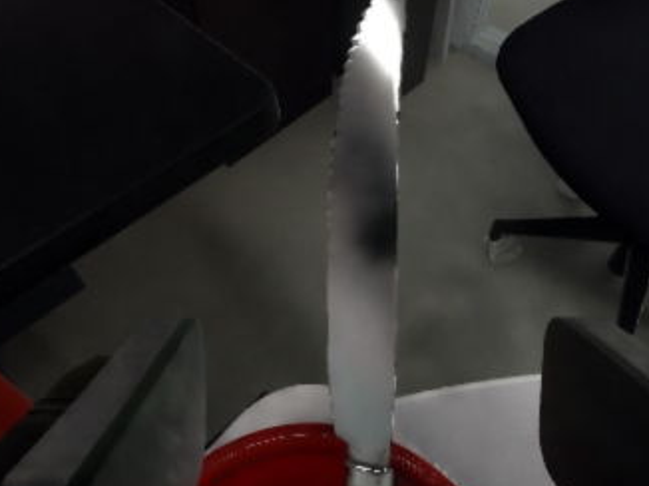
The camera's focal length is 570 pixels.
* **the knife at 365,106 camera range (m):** 0.124
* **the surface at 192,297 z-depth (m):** 1.078
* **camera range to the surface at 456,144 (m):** 1.292
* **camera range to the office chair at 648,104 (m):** 0.712
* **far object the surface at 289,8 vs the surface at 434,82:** surface at 434,82
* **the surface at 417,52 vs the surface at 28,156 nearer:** surface at 28,156
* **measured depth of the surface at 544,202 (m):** 1.201
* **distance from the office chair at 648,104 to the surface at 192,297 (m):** 0.803
